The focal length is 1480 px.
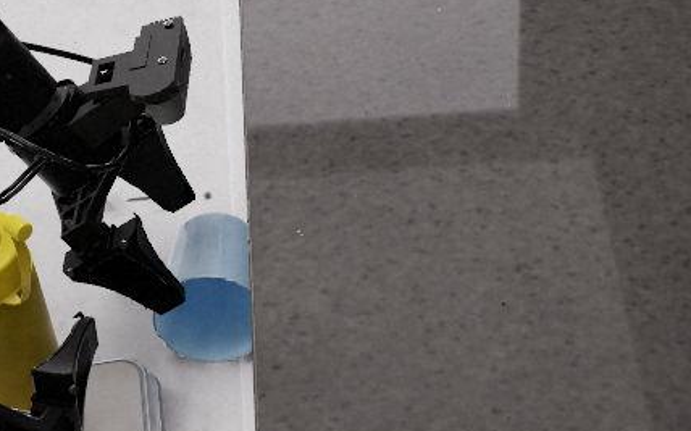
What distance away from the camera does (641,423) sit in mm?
804

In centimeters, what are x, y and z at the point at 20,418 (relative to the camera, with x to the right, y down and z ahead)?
(-16.6, 10.4, 75.3)

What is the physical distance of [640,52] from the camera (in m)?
1.04

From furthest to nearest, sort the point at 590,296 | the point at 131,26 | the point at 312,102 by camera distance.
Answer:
the point at 131,26 > the point at 312,102 > the point at 590,296

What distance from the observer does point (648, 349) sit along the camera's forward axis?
0.84 m

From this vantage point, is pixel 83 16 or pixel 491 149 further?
pixel 83 16

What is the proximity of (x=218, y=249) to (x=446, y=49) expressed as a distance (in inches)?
8.99

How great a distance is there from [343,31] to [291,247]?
225mm

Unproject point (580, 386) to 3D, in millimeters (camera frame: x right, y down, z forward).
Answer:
(131, 95, 826)

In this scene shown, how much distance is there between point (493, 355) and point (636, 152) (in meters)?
0.20

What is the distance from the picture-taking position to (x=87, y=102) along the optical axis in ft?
2.94

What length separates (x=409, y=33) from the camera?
107.5cm

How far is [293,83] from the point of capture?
3.415 feet

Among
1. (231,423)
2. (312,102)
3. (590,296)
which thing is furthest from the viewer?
(312,102)

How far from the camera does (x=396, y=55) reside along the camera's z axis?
1.06m

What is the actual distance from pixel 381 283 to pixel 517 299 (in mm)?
82

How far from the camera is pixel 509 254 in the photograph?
90.5 centimetres

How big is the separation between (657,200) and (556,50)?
166 millimetres

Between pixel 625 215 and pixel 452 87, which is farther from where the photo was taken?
pixel 452 87

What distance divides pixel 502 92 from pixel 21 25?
474 millimetres

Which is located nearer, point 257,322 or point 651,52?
point 257,322

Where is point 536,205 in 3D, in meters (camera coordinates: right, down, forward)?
(0.120, -0.006, 0.934)

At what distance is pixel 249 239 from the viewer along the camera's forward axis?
3.044ft
